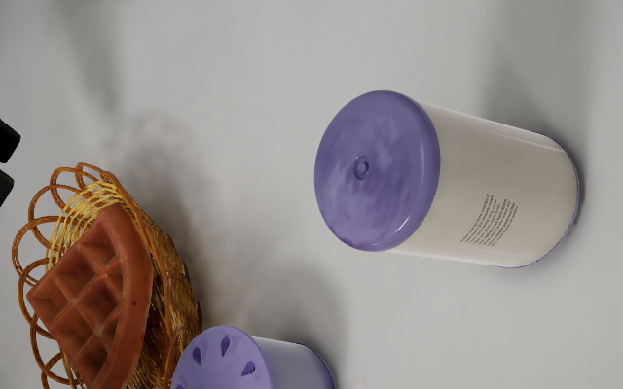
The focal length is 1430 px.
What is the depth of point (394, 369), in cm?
70.7
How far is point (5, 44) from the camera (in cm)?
101.4
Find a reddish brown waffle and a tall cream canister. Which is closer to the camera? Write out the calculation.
Reddish brown waffle: at (81, 285), depth ≈ 82.0 cm
Tall cream canister: at (514, 221), depth ≈ 60.8 cm
Comparison: 60.8 < 82.0
Answer: tall cream canister
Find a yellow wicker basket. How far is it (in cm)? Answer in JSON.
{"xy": [190, 328], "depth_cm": 78.7}
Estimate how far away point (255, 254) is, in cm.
79.3
